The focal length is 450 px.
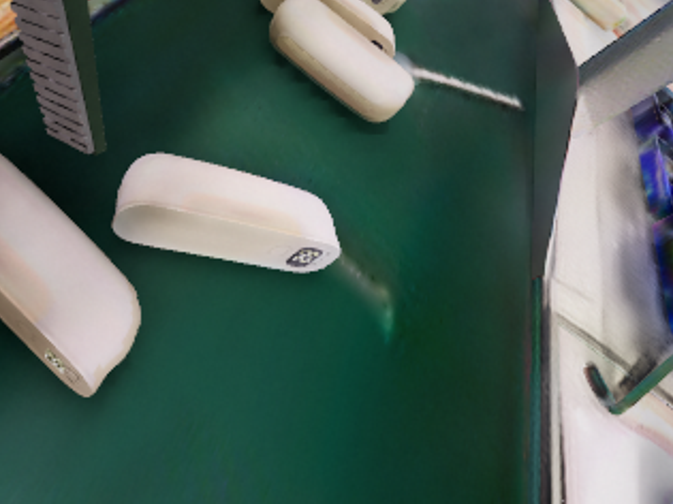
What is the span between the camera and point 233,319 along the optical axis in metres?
0.208

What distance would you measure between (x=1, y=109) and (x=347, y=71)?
21.1 centimetres

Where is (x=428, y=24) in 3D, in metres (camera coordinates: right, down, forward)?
(0.077, -0.225, 0.476)

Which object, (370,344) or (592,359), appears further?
(592,359)

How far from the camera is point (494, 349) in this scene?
1.036 feet

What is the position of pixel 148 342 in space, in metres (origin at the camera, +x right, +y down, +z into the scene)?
(-0.082, 0.039, 0.177)

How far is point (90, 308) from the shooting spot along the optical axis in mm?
136

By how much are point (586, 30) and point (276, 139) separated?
64.7 cm

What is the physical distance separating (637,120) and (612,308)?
1.132ft

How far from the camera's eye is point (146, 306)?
18.2 centimetres

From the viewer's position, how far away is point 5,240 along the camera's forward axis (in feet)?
0.414

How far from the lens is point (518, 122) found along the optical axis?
488 mm

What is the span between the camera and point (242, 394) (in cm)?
19.5

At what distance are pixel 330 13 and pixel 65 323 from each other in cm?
27.0

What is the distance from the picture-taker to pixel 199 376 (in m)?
0.186

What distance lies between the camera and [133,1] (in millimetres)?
252

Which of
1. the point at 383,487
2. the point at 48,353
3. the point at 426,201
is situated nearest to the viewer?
the point at 48,353

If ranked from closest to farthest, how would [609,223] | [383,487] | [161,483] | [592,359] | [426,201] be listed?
[161,483] → [383,487] → [426,201] → [592,359] → [609,223]

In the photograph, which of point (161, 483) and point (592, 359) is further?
point (592, 359)

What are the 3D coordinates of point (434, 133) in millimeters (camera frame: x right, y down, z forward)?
(68, -96, 390)

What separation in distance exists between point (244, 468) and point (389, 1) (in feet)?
1.267

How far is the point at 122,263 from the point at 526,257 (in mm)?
306
